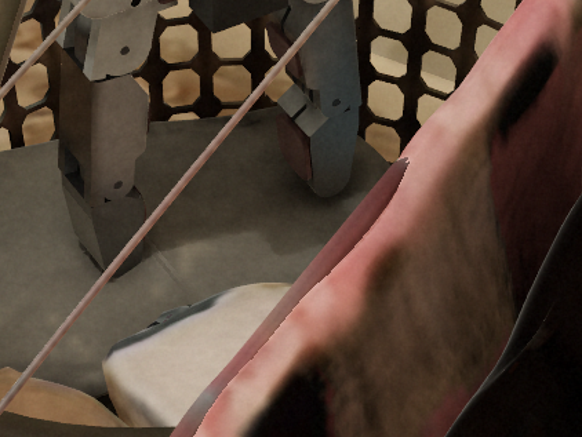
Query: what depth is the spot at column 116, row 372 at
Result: about 1.886 metres
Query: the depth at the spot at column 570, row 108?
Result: about 1.245 metres
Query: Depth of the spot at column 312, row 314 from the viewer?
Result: about 1.138 metres
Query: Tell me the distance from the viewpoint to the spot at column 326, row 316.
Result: about 1.142 metres
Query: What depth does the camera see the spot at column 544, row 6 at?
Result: about 1.221 metres
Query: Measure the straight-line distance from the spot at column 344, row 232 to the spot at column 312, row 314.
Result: about 0.029 metres
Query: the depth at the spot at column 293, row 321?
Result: about 1.134 metres
